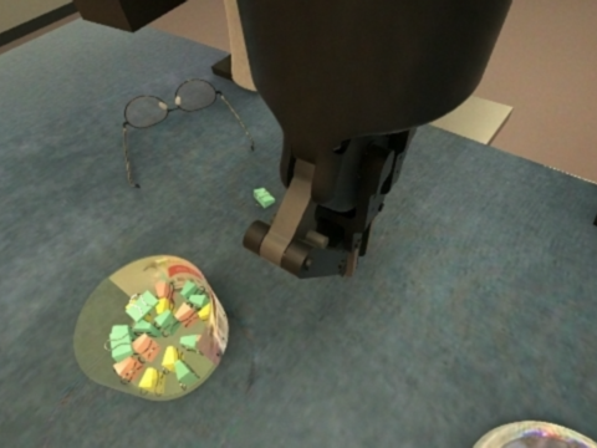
Q1. quick q: the binder clip @ (128, 365) under 0.12 m from the cam?
A1. no

Q2. Please tell me the depth of the eyeglasses @ (202, 96) as seen from the camera. Reply in plain English.
A2. 0.445 m from the camera.

Q3. Please report the distance between the lens and the point at (273, 79). Reply in plain English.
A3. 0.091 m or so.

Q4. What is the distance between the point at (315, 90) and the point at (481, 14), measured point to point? Reply in plain English.
A4. Around 0.039 m, point to point.

Q5. Is the camera closer to the point at (289, 92) than to the point at (511, 75)?
A5. yes

Q6. what's the real distance the eyeglasses @ (202, 96) to the binder clip @ (128, 365)
Reply in plain English.
A6. Estimated: 0.346 m.

